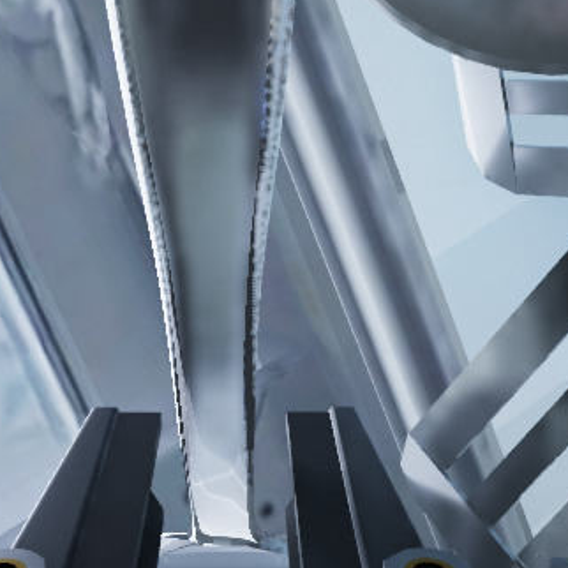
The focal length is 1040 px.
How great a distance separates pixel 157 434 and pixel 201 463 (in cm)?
1.3

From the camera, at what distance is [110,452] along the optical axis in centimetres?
16.5

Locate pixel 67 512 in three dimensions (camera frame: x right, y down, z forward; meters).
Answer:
(-0.030, 0.032, 0.144)

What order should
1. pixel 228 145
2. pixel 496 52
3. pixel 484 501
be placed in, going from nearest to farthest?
1. pixel 228 145
2. pixel 496 52
3. pixel 484 501

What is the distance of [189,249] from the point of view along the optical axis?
125mm

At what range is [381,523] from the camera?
14.3 cm

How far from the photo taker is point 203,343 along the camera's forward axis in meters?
0.139

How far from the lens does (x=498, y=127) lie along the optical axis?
23.5 cm

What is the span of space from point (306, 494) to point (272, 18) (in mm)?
77

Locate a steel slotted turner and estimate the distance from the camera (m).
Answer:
[489, 143], 0.239 m

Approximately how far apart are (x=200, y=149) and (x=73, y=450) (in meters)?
0.070

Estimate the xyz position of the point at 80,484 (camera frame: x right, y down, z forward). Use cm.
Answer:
(-3.0, 2.9, 15.3)

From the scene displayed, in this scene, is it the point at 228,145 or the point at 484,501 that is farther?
the point at 484,501

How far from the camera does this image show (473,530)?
23.2 cm

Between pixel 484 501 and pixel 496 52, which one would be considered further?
pixel 484 501

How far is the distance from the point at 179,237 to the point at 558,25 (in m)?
0.107

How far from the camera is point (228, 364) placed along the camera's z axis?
14.2 centimetres

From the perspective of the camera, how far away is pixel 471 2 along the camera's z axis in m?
0.203
